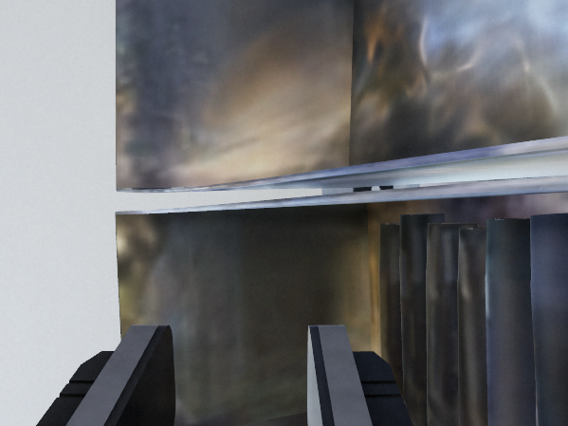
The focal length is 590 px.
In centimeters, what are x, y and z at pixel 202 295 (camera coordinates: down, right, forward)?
(4.2, -4.2, 30.0)

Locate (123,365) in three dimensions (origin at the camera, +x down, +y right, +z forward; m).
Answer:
(0.024, -0.026, 0.094)

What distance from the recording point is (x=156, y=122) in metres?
0.29

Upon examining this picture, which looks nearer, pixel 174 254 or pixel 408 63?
pixel 408 63

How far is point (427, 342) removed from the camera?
0.23 meters

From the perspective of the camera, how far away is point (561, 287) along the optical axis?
0.16 meters

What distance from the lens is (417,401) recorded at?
0.25 metres

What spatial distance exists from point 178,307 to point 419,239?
126 mm

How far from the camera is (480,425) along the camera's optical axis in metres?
0.21

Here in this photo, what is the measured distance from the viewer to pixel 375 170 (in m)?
0.11

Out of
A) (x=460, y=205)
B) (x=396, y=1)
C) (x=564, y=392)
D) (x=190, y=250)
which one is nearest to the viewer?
(x=564, y=392)

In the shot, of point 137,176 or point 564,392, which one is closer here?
point 564,392

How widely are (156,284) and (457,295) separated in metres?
0.15

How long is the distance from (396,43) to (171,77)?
0.369 feet

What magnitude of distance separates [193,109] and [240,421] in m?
0.16

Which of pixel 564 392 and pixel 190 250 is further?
pixel 190 250

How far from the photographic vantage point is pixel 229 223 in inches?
11.96

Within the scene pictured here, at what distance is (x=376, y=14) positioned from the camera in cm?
29.7

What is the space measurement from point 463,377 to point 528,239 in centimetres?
6.0

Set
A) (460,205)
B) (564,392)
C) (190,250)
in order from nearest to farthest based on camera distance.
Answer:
(564,392) < (460,205) < (190,250)

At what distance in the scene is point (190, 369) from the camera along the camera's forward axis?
298 mm

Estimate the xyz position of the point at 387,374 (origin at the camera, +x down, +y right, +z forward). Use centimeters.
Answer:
(2.7, 1.7, 9.9)

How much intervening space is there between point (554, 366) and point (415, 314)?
0.298 feet
